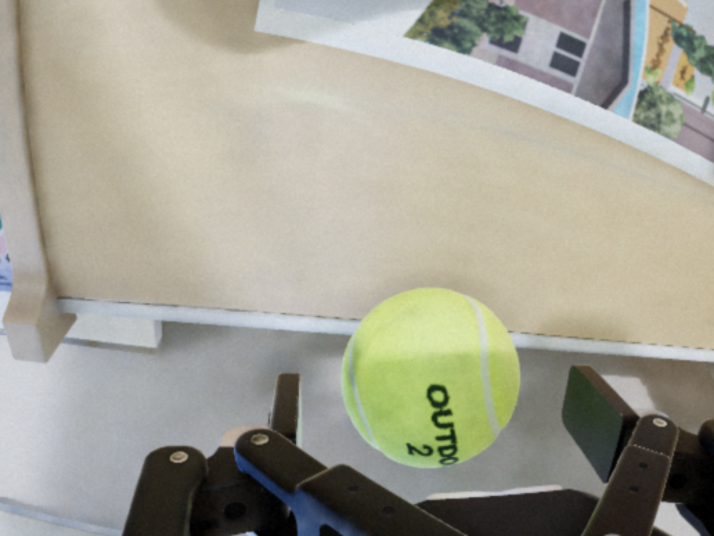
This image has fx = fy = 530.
The green ball seen at (433,402) lies at roughly 158 mm from the camera.
The distance of pixel (657,352) from the green ball seen at (433,402) is about 147 mm.
Pixel (670,513) sits deeper in the scene than pixel (471,334), by 107 mm.
Pixel (379,310) sits 182 mm from the camera.
Measured from the camera, the farther of pixel (657,352) and pixel (545,155) is pixel (657,352).
The Euclidean distance from pixel (379,310) to pixel (471,334) measures 34 mm.
The camera depth at pixel (482,205) is 195 mm.
